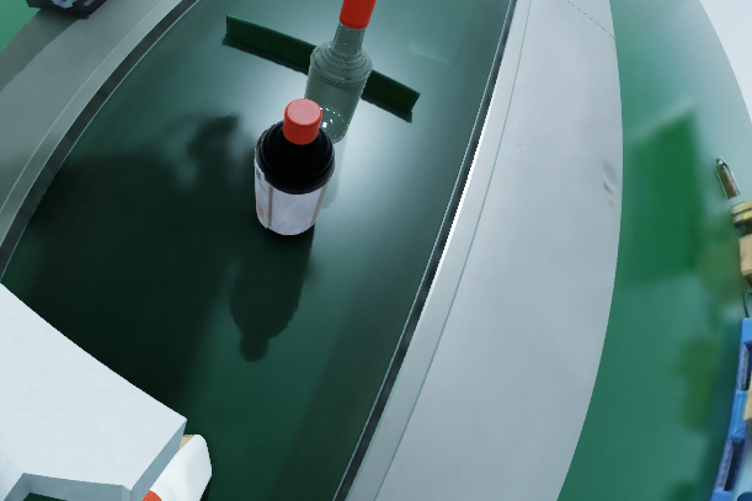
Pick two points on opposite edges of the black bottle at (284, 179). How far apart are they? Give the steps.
Actual size ≈ 7.0 cm
Endpoints: (254, 179), (330, 179)
Size in the image = 330 - 254 = 76 px
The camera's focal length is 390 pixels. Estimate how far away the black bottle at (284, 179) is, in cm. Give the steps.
Depth = focal length × actual size / size in the image = 390 × 7.0 / 76 = 35.9 cm
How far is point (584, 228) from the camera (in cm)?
54.9
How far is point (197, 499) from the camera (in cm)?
30.5
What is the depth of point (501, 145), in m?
0.532
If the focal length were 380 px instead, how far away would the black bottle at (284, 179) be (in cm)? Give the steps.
Depth = focal length × actual size / size in the image = 380 × 7.0 / 76 = 35.0 cm
